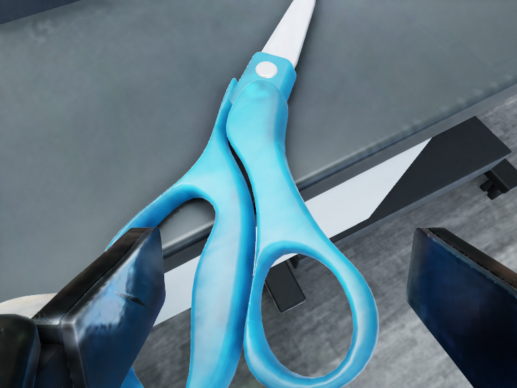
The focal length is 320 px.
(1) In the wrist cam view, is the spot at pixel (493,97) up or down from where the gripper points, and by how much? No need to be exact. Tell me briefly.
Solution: Roughly 4 centimetres up.
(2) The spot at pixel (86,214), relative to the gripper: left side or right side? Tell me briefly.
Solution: My answer: left.
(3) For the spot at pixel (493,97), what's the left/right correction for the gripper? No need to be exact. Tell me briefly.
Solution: About 10 centimetres to the right.
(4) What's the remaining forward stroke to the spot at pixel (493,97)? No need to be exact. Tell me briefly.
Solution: 7 centimetres along the approach axis.
